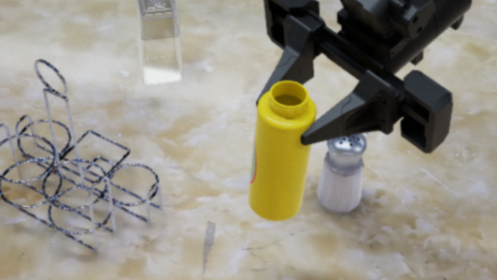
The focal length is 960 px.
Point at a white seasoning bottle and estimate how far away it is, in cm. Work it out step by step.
Position in the image: (340, 197)
Endpoints: (319, 179), (361, 186)
Size in pixels = sqrt((361 - 319)**2 + (186 - 179)**2) = 43 px
True size ~ 4.2 cm
Distance from the camera = focal length * true size / size in pixels = 960 * 4.2 / 43 = 93.8 cm
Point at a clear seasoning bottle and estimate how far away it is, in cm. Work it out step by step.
Position in the image: (167, 67)
Endpoints: (138, 39), (180, 36)
Size in pixels = sqrt((180 - 138)**2 + (39 - 36)**2) = 42 px
True size ~ 4.6 cm
Distance from the camera = focal length * true size / size in pixels = 960 * 4.6 / 42 = 105.1 cm
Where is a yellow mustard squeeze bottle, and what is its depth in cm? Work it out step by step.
Position in the image: (284, 165)
Endpoints: (253, 146), (310, 155)
Size in pixels = sqrt((310 - 253)**2 + (155 - 146)**2) = 58 px
True size ~ 4.7 cm
Distance from the camera = focal length * true size / size in pixels = 960 * 4.7 / 58 = 77.8 cm
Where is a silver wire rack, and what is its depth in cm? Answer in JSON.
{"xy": [51, 198], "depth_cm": 91.6}
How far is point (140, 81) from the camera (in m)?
1.072
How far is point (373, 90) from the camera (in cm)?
74.2
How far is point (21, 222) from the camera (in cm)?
93.5
